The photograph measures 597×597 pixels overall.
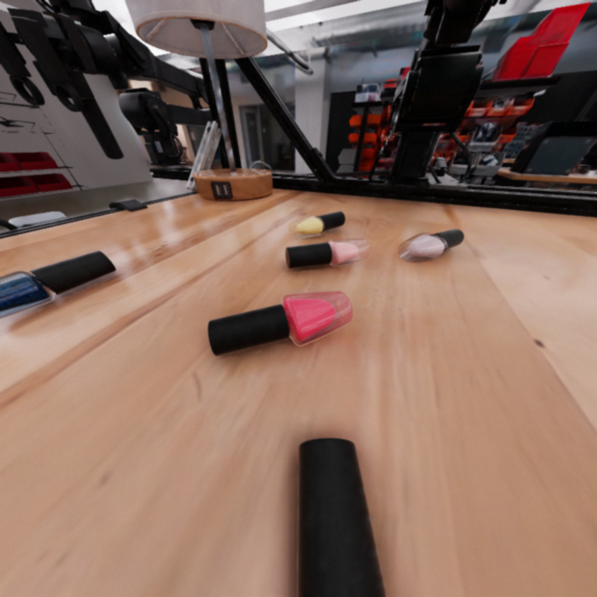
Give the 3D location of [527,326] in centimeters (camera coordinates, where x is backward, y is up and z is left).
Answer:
(-9.4, -1.5, -11.9)

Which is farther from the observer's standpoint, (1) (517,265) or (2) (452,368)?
(1) (517,265)

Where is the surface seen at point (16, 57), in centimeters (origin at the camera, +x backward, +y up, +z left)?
(-29.2, 38.8, 45.4)

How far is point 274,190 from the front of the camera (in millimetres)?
379

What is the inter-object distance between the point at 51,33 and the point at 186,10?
0.328 metres

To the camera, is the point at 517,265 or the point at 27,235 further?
the point at 27,235

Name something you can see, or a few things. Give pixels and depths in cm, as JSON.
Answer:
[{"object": "table lamp", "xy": [150, 19], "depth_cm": 18.4}, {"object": "pink nail polish", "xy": [305, 321], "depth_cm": 7.4}, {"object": "pale yellow nail polish", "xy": [298, 231], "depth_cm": 16.5}, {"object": "dark blue nail polish", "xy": [16, 298], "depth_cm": 9.1}]

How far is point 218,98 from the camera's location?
0.265 metres

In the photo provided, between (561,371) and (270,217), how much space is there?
0.255 meters

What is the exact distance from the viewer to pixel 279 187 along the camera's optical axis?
385 millimetres

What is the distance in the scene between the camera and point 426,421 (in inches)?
2.41

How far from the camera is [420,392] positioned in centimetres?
6.8

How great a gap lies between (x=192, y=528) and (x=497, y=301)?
6.64 inches

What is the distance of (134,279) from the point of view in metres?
0.125

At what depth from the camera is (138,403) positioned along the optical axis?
6.5 centimetres

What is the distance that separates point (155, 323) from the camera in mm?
94

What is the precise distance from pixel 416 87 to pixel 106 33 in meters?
0.585

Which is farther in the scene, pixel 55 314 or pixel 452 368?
pixel 55 314
